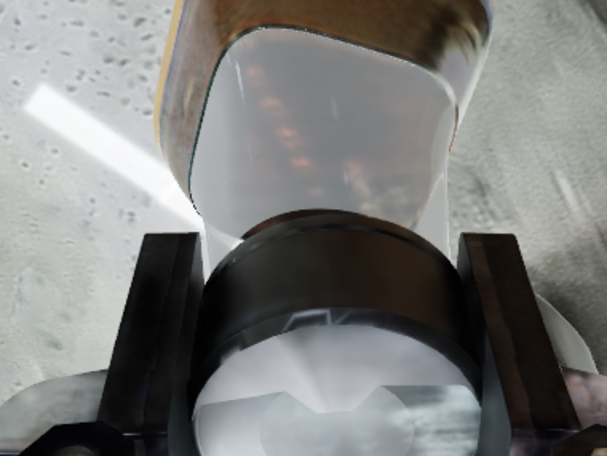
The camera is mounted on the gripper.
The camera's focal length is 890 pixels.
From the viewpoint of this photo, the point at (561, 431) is 9 cm away.
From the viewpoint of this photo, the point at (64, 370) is 38 cm away.
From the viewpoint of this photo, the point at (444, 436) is 10 cm away.
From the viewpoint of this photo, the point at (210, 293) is 11 cm away.
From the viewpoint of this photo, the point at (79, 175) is 33 cm away.
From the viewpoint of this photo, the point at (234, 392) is 10 cm away.
